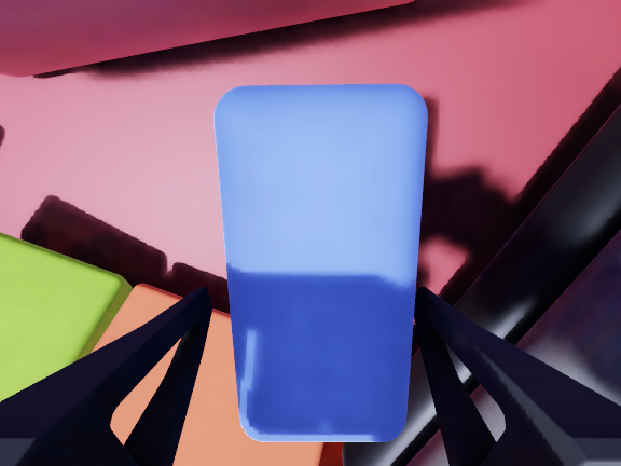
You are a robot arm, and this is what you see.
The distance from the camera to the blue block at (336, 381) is 12.0 centimetres.
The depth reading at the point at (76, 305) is 27.9 centimetres.
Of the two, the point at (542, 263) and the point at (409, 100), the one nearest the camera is the point at (409, 100).
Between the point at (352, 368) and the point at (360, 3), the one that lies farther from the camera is the point at (360, 3).
